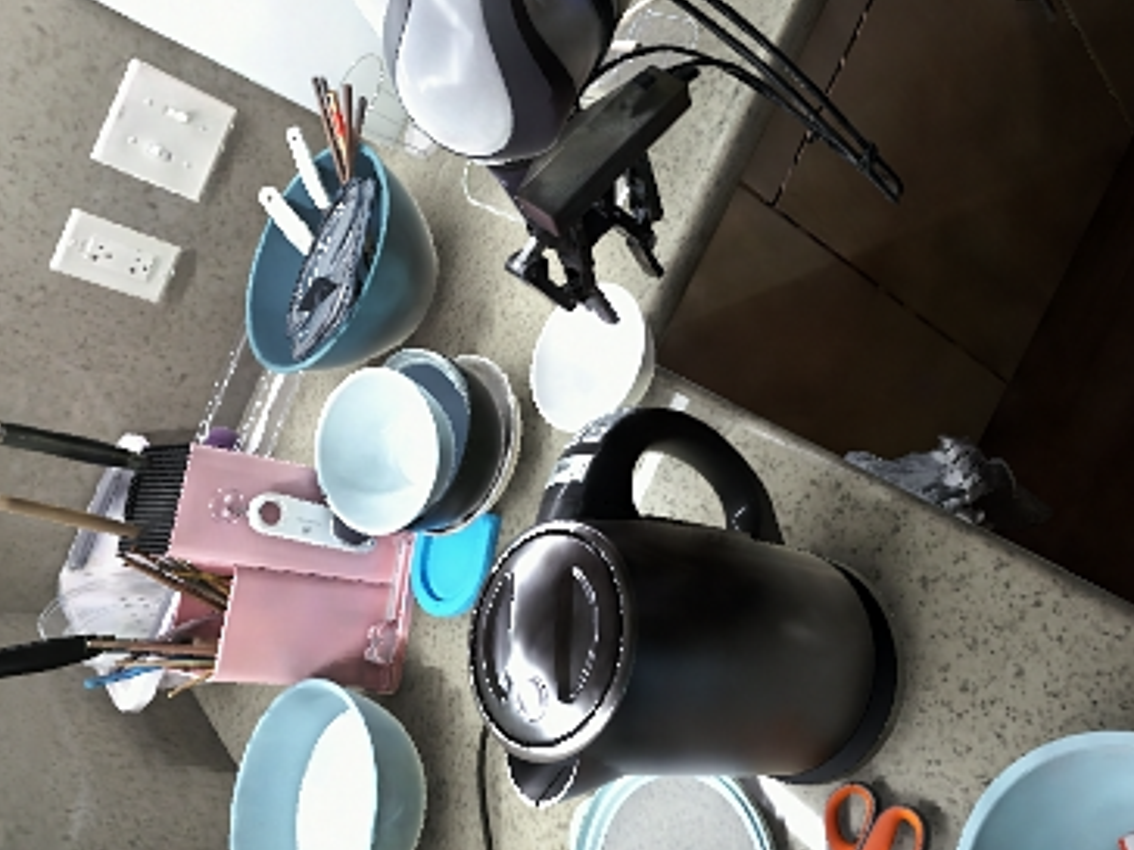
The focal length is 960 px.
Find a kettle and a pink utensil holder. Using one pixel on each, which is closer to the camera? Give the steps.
Kettle: at (714, 652), depth ≈ 49.7 cm
Pink utensil holder: at (294, 639), depth ≈ 87.3 cm
Compare the depths: 49.7 < 87.3
Closer: kettle
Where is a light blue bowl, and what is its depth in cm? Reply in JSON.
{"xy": [1042, 807], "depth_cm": 51.3}
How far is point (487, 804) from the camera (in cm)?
82.3
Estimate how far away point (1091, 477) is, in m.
1.427
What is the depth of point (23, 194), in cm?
100.7
